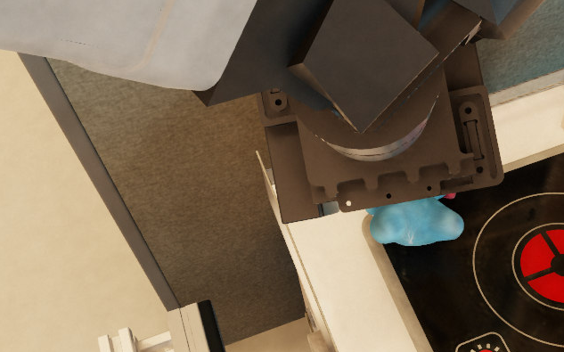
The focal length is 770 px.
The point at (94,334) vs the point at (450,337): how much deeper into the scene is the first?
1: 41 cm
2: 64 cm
2
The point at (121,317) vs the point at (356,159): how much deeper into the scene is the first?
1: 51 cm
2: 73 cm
2
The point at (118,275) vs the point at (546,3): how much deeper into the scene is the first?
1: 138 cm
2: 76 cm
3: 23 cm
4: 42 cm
4
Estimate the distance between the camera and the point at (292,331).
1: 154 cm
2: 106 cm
2
